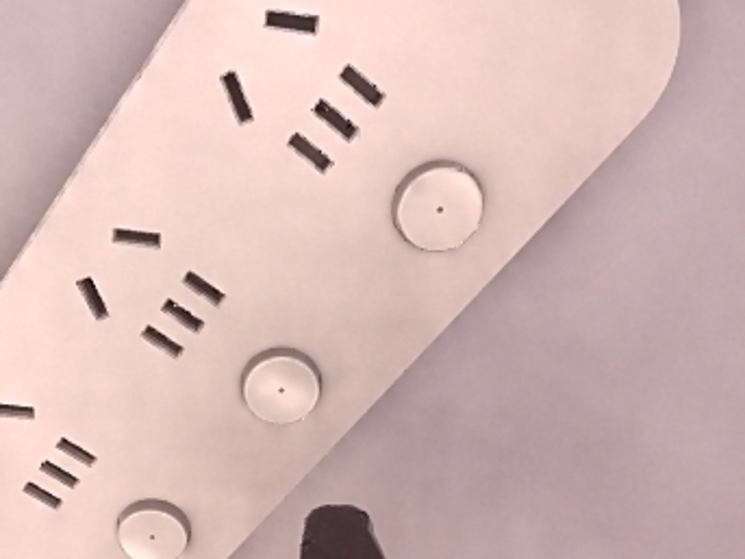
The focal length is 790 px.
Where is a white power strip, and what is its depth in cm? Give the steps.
Position in the image: (294, 216)
Edge pixels: (93, 140), (371, 404)
Apparent size = sqrt((371 - 93)^2 + (404 - 140)^2) = 383 px
Physical size ≈ 6.7 cm
Distance = focal length * physical size / apparent size = 790 * 6.7 / 383 = 13.8 cm
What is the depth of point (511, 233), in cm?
13.3
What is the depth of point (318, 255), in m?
0.135
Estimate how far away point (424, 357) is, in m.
0.177
